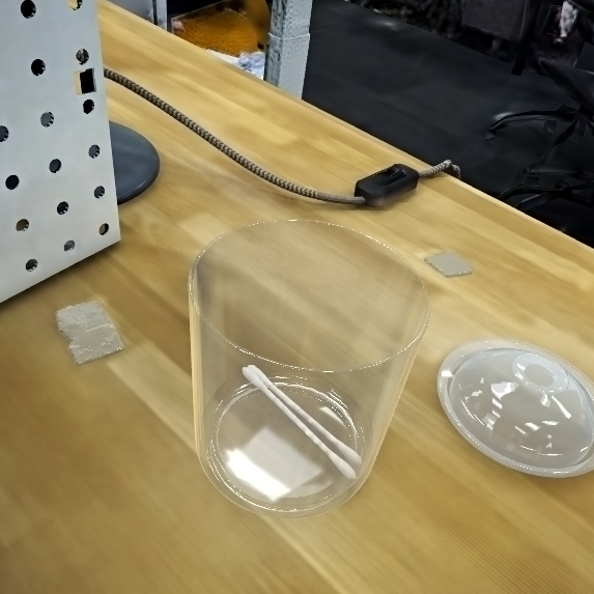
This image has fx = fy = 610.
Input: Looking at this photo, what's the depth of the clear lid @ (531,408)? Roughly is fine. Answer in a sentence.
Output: In this image, the depth of the clear lid @ (531,408) is roughly 29 centimetres.
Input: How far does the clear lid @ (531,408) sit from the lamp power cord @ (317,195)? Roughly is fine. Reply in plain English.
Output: Straight-line distance, the lamp power cord @ (317,195) to the clear lid @ (531,408): 23 centimetres.
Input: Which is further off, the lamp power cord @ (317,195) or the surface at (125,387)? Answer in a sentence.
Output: When the lamp power cord @ (317,195) and the surface at (125,387) are compared by camera distance, the farther is the lamp power cord @ (317,195).
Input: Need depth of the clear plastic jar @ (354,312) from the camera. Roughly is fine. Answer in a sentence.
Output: From the viewpoint of this photo, the clear plastic jar @ (354,312) is 27 centimetres away.
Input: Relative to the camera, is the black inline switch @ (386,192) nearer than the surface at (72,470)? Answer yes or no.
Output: No
